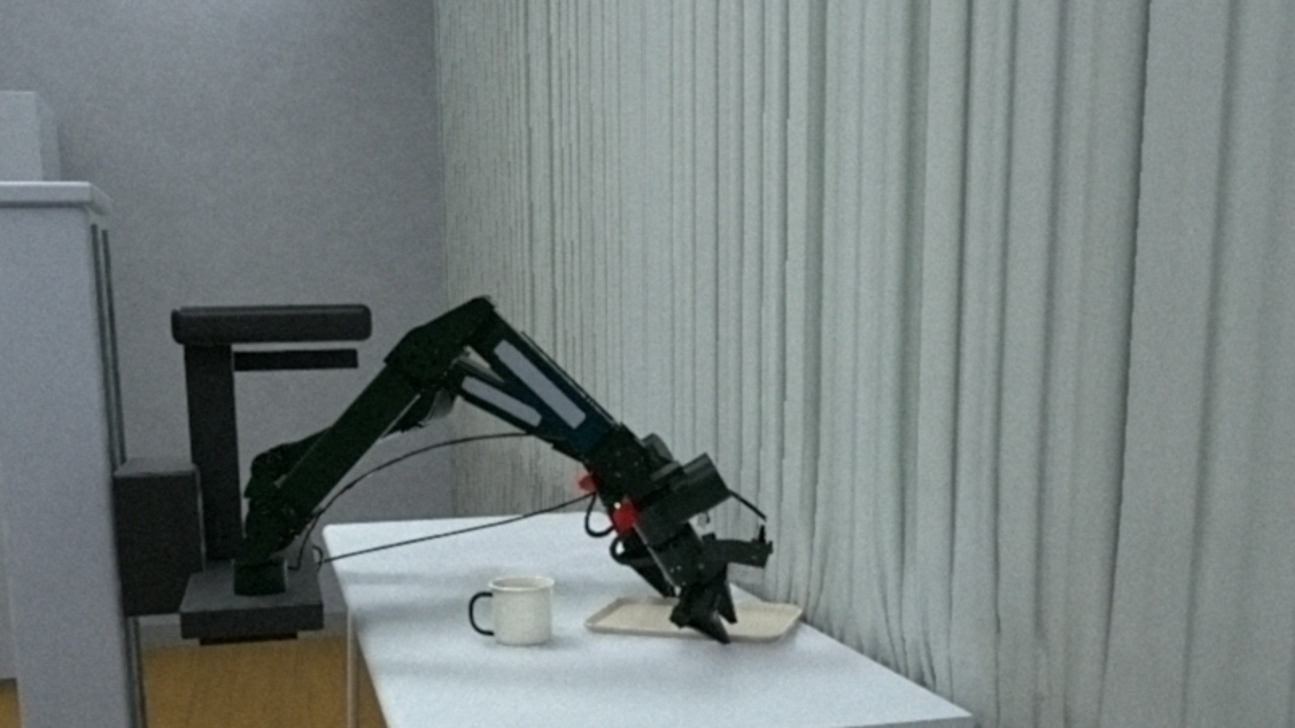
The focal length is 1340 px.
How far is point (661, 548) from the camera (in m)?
1.54
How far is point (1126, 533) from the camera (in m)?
1.07
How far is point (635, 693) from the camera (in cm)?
140.2
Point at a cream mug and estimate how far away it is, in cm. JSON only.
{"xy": [516, 627], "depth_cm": 160.0}
